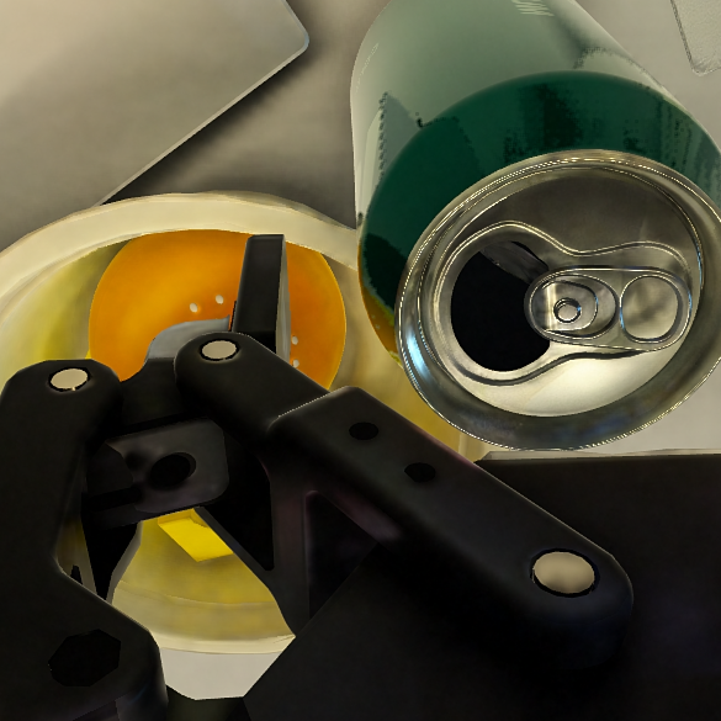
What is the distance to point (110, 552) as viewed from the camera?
0.383ft

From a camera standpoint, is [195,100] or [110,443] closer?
[110,443]

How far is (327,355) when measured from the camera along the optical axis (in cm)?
25.4

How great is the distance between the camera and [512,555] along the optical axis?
7.9 centimetres

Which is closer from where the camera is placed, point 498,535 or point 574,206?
point 498,535

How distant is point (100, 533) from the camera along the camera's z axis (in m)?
0.12

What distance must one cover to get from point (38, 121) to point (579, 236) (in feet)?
0.46

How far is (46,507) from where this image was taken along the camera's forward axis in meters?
0.09

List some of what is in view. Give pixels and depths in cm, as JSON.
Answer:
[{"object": "green can", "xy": [590, 224], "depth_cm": 13.2}]

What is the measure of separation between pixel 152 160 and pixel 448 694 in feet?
0.58

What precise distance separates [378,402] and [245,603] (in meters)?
0.20

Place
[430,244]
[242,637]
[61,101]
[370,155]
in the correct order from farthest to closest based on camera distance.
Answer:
[242,637], [61,101], [370,155], [430,244]

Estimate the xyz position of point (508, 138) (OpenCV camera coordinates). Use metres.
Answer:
(0.022, -0.032, 0.129)

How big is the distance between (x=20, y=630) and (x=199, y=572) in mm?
214

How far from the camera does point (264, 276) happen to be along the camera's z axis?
139 millimetres

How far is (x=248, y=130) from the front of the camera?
24.5 cm

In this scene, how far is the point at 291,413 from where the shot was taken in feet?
0.32

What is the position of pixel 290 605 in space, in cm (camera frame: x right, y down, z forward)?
(-0.9, 3.1, 11.1)
